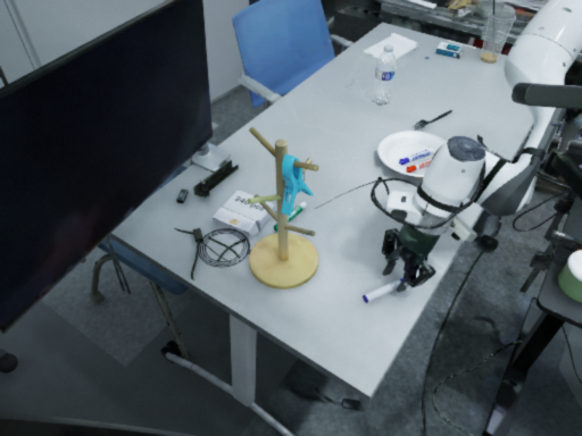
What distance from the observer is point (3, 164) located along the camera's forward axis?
67.7 cm

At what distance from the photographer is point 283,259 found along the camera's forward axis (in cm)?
109.7

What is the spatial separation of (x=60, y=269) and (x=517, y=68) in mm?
921

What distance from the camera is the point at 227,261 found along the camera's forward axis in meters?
1.121

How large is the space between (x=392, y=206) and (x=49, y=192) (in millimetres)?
608

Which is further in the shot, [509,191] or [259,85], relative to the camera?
[259,85]

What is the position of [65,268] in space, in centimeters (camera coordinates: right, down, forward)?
(-42.0, 9.4, 87.6)

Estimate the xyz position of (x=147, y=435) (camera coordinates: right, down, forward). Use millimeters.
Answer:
(-51, 76, 165)

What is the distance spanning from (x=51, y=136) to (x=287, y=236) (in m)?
0.508

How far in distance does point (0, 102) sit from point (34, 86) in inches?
2.24

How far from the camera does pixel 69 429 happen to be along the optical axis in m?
0.135

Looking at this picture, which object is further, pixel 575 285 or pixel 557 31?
pixel 575 285

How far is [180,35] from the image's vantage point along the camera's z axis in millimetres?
939

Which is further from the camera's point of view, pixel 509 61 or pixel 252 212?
pixel 252 212

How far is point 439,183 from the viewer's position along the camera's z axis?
2.756 feet

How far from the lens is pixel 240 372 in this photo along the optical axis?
4.394 ft

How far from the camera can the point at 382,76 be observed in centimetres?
151.5
